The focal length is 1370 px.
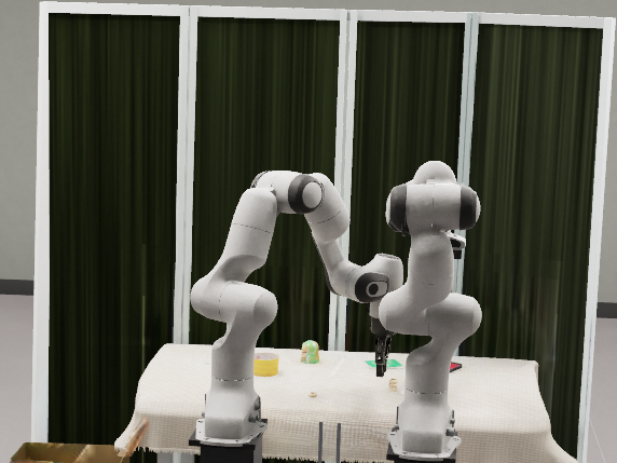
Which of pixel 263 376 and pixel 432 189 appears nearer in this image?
pixel 432 189

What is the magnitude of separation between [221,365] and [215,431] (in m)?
0.169

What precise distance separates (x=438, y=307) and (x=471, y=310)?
0.272 feet

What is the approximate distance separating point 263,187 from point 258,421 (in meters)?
0.607

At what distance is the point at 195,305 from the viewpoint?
138.63 inches

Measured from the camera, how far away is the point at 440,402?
135.16 inches

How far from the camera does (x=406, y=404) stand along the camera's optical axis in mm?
3450

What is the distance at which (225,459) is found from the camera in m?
3.510

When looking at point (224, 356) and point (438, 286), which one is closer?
point (438, 286)

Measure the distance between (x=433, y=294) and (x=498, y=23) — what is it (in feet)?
4.214

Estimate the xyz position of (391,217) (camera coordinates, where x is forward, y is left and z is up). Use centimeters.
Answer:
(323.2, -19.5, 3.3)

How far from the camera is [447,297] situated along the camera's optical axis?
340.5cm

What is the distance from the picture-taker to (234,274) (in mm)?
3502

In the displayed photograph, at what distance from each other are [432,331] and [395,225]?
331 mm

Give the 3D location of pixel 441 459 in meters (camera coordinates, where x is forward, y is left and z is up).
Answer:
(3.356, -0.328, -0.560)

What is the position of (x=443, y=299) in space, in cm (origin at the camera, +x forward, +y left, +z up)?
(331.8, -32.9, -16.5)

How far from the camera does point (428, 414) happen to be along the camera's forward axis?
340.5 cm

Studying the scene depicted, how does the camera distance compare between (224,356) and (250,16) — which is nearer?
(224,356)

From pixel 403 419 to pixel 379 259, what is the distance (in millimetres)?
552

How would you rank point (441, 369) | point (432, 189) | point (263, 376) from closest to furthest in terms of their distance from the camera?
point (432, 189) < point (441, 369) < point (263, 376)

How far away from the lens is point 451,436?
3.418m

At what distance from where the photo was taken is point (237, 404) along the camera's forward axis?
346.4cm

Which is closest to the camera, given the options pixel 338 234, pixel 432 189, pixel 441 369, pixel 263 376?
pixel 432 189
